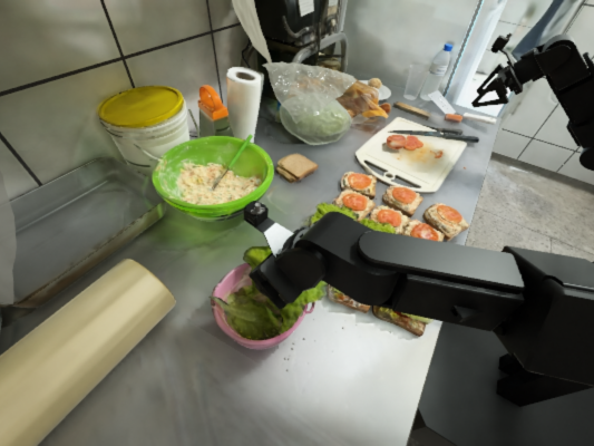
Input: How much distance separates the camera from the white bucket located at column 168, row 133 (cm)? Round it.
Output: 67
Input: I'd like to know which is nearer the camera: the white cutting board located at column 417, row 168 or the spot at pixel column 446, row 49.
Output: white cutting board located at column 417, row 168
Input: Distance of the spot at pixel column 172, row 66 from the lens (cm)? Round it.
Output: 81
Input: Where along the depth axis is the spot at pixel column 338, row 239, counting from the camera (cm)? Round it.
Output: 30
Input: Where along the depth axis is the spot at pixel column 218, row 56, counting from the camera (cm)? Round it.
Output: 92
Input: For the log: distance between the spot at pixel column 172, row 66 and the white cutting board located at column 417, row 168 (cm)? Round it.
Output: 78
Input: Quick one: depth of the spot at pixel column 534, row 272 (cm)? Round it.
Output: 24
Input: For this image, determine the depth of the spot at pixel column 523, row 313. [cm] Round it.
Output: 25
